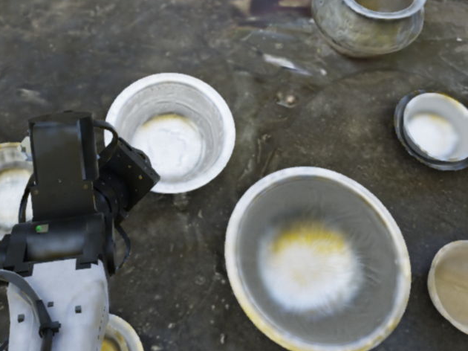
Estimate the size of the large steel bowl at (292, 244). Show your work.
True size ≈ 22.0 cm
Opposite edges: (255, 325), (379, 201)
Size in pixels = √((379 - 255)² + (325 - 201)²) = 175 px
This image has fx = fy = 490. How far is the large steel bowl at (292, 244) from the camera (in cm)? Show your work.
Depth = focal length · true size / size in pixels = 490 · 22.0 / 175 = 61.6 cm
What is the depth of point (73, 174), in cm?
40.0
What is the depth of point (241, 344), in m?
0.60
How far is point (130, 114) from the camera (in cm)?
69.3
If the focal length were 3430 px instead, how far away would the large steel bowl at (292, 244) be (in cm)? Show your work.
Depth = focal length · true size / size in pixels = 3430 · 22.0 / 175 = 431.2 cm
